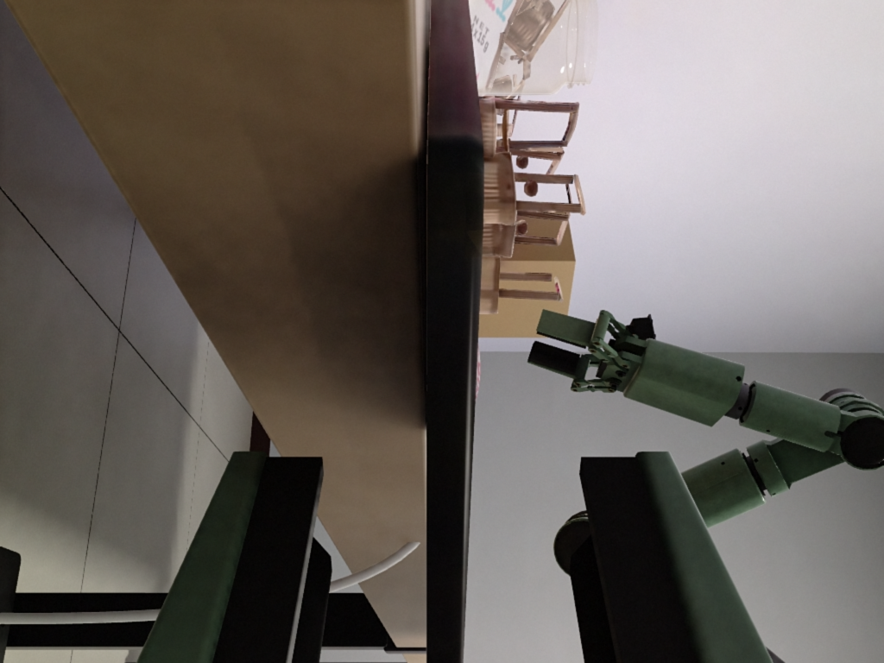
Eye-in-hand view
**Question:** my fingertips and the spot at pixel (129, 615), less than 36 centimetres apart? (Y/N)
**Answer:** Y

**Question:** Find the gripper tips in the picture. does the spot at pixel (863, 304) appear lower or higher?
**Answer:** higher

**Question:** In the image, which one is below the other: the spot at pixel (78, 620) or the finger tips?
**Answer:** the spot at pixel (78, 620)

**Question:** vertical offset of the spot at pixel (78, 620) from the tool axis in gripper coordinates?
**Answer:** down by 13.9 centimetres

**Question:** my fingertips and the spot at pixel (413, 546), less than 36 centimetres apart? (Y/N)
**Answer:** Y

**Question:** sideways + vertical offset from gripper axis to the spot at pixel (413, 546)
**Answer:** left by 1.1 centimetres / down by 12.7 centimetres

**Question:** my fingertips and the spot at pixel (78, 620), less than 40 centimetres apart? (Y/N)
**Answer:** Y

